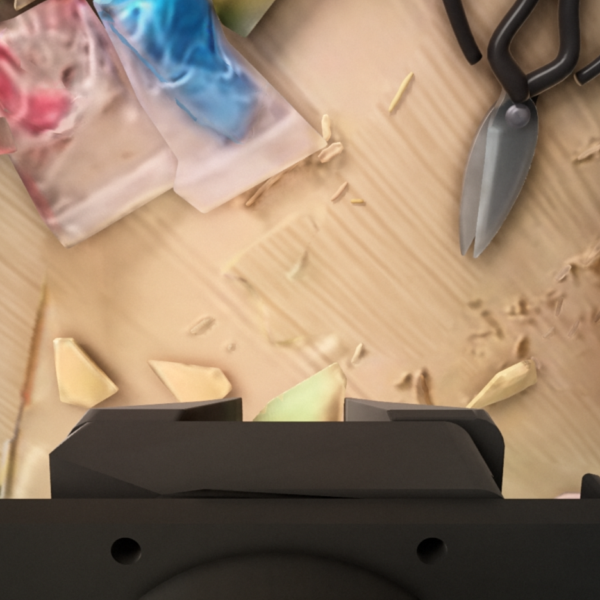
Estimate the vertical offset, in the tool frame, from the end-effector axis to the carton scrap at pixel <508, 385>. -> Down by 0.016m
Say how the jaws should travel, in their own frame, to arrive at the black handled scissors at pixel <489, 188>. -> Right by 0.072m, then up by 0.066m, then forward by 0.054m
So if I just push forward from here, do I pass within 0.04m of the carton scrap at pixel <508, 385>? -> No
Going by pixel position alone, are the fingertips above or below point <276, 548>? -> Above
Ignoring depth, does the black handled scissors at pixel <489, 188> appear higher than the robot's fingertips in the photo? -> Yes
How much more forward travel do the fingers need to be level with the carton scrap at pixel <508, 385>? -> 0.067m
